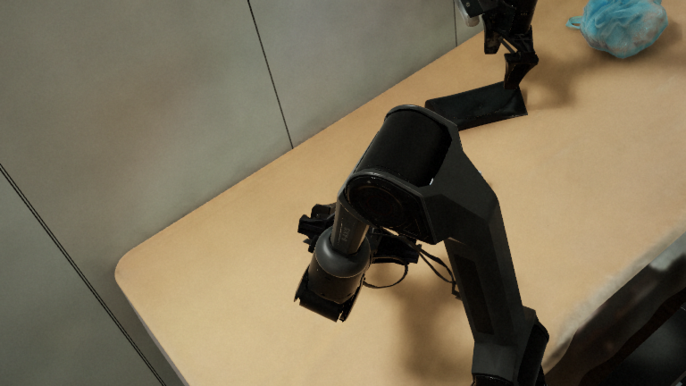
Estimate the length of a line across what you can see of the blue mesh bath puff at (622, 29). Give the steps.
Actual span ≈ 18.4 cm
Edge pixels: (569, 29), (665, 29)
Span in the image = 665 - 569 = 96 px
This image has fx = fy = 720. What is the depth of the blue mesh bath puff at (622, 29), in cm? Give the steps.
Depth = focal length × actual span / span in the image = 720 × 18.4 / 96 = 138.0 cm
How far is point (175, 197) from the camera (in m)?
1.219
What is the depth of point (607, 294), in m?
1.002
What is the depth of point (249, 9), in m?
1.127
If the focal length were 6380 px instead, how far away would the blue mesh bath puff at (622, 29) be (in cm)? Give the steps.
Depth = focal length × actual span / span in the image = 6380 × 18.4 / 96 = 1222.8 cm
